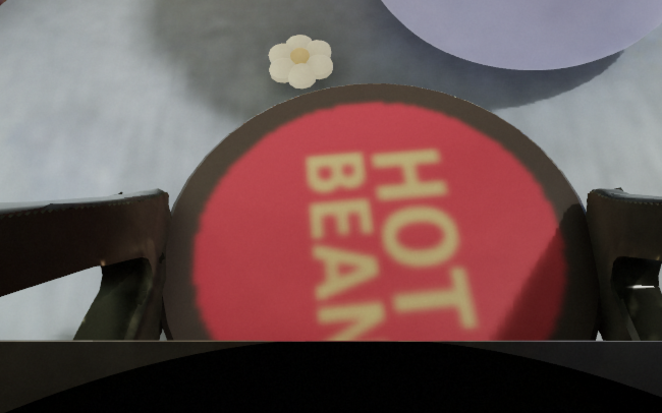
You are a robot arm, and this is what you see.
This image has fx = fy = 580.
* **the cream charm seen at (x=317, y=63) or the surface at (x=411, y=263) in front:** surface at (x=411, y=263)
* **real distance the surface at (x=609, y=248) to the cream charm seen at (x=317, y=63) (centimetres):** 10.8
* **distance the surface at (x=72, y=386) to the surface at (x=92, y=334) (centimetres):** 7.2
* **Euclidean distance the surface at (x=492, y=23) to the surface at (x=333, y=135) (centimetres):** 6.5
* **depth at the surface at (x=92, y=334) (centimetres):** 8.2
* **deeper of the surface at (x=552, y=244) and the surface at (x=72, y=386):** surface at (x=552, y=244)
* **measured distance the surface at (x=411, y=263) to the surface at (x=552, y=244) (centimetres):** 2.3
